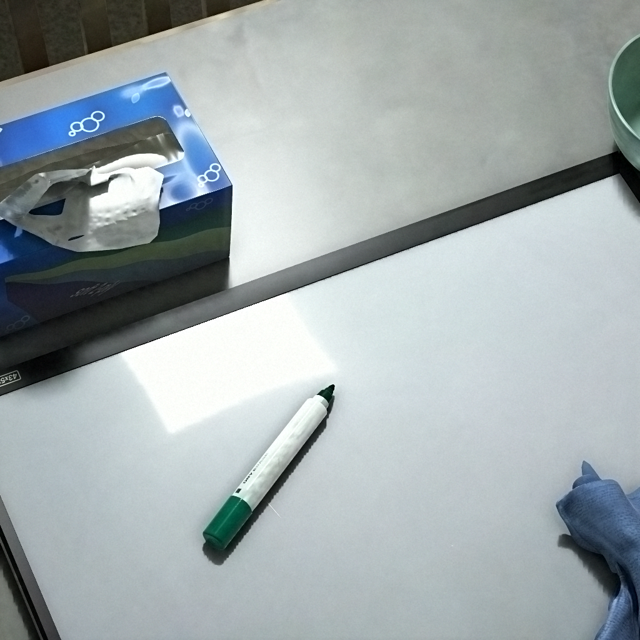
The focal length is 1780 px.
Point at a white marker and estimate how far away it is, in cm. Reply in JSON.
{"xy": [254, 483], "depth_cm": 125.4}
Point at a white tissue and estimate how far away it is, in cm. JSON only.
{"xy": [115, 196], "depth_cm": 129.2}
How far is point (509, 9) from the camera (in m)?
1.561
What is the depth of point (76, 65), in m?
1.494
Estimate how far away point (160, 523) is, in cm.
125.1
